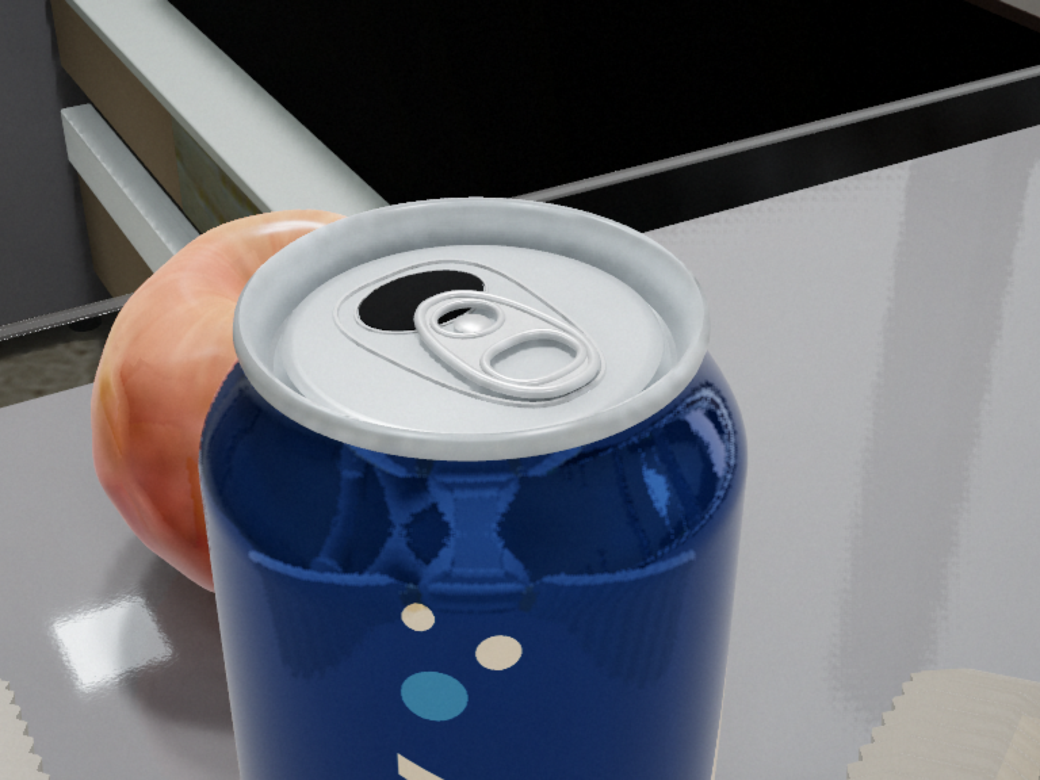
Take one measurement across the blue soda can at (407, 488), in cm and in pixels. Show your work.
True size: about 6.1 cm
Edge pixels: (200, 488), (746, 488)
Size in pixels = 746 - 200 = 546 px
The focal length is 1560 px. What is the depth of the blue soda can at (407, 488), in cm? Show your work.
Depth = focal length * true size / size in pixels = 1560 * 6.1 / 546 = 17.4 cm
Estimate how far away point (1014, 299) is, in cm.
42.2
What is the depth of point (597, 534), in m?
0.163
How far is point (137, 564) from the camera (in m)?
0.329
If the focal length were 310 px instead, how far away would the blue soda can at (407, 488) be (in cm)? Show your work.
Depth = focal length * true size / size in pixels = 310 * 6.1 / 546 = 3.5 cm
